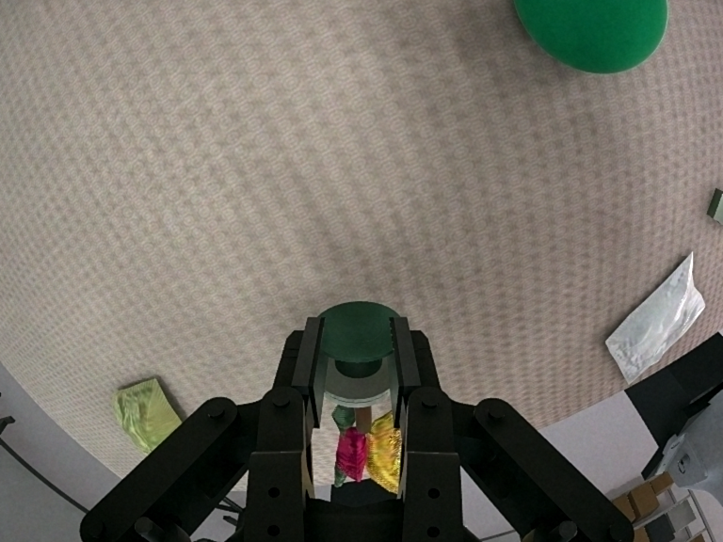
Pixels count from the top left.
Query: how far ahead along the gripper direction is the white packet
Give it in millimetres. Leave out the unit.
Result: 45
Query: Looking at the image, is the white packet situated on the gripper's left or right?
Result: right
